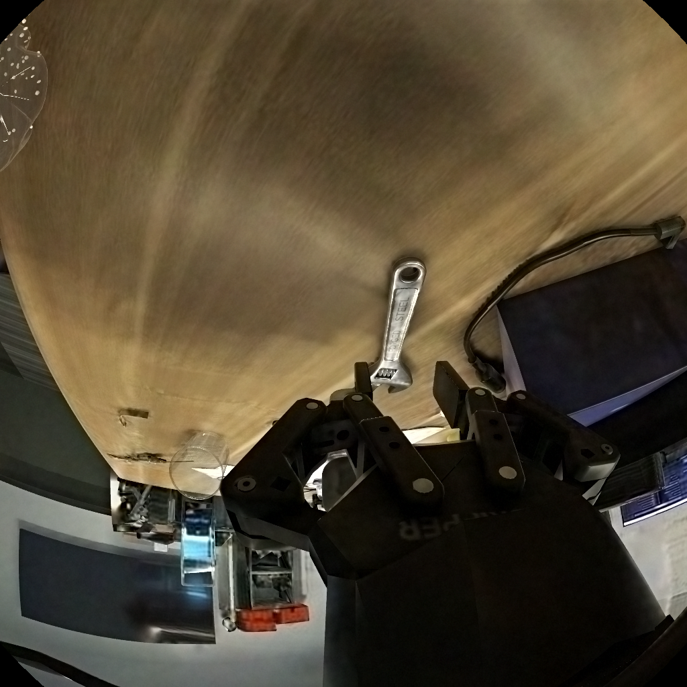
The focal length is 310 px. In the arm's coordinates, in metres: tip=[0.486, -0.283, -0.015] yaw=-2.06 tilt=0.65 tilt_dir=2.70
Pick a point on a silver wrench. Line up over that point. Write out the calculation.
Silver wrench: at (382, 374)
Going straight down, the gripper lands at: (393, 330)
Error right in the image ~ -0.001 m
Error up in the image ~ -0.060 m
Image right, in the arm's axes = (cos(yaw), sin(yaw)) = (cos(-2.06), sin(-2.06)) = (-0.470, -0.883)
Image up, in the arm's axes = (-sin(yaw), cos(yaw)) = (0.883, -0.470)
Move = error right * image right + error up * image up = -0.001 * (-0.470, -0.883) + (-0.060) * (0.883, -0.470) = (-0.053, 0.029) m
New position = tip + move = (0.486, -0.283) + (-0.053, 0.029) = (0.433, -0.254) m
Length of the move = sqrt((-0.053)**2 + 0.029**2) = 0.060 m
Lined up to begin with (within 0.02 m)? 0.060 >= 0.02, so no
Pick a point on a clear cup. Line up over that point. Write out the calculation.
Clear cup: at (211, 446)
Going straight down, the gripper lands at: (393, 330)
Error right in the image ~ -0.207 m
Error up in the image ~ -0.233 m
Image right, in the arm's axes = (cos(yaw), sin(yaw)) = (cos(-2.06), sin(-2.06)) = (-0.470, -0.883)
Image up, in the arm's axes = (-sin(yaw), cos(yaw)) = (0.883, -0.470)
Move = error right * image right + error up * image up = -0.207 * (-0.470, -0.883) + (-0.233) * (0.883, -0.470) = (-0.108, 0.292) m
New position = tip + move = (0.486, -0.283) + (-0.108, 0.292) = (0.378, 0.009) m
Length of the move = sqrt((-0.108)**2 + 0.292**2) = 0.311 m
Lined up to begin with (within 0.02 m)? 0.311 >= 0.02, so no
